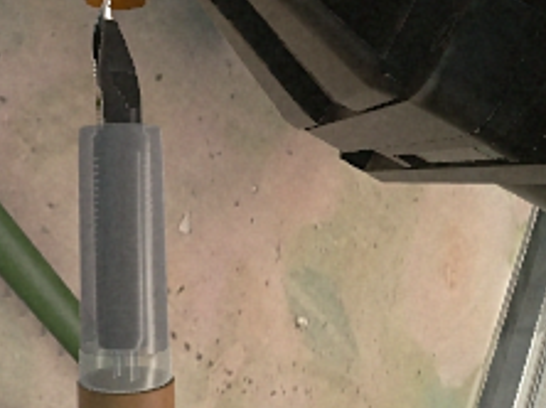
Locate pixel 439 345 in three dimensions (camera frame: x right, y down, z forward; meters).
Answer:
(0.068, 0.059, 0.321)

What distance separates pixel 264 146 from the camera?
0.242 meters

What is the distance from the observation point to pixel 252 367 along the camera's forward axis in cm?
23.8

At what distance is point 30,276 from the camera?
168mm

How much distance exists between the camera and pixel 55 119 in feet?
0.603

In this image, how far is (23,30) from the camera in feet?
0.579

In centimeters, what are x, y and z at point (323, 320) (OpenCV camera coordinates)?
(1.7, 4.1, 26.4)

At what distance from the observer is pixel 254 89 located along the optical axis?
0.238m

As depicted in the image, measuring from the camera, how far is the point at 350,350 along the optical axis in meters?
0.276

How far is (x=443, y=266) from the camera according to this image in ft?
1.062

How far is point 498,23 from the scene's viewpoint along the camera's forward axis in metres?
0.104
